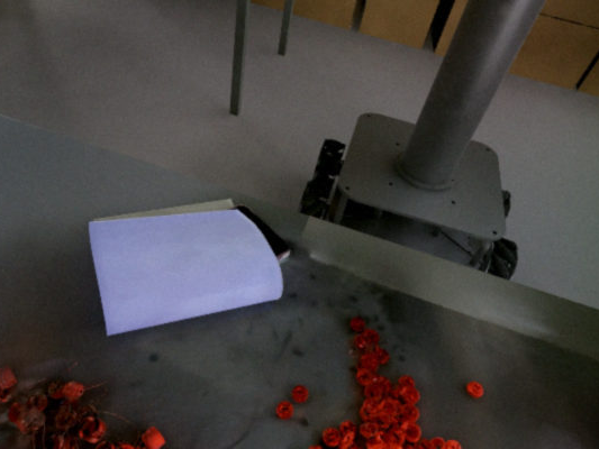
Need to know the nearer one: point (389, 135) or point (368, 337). point (368, 337)
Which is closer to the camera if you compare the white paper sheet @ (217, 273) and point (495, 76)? the white paper sheet @ (217, 273)
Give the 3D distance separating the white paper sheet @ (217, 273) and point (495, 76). 97 cm
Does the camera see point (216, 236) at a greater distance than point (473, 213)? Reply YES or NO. NO
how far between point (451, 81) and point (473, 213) 38 cm
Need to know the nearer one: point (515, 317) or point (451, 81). point (515, 317)
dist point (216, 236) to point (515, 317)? 31 cm
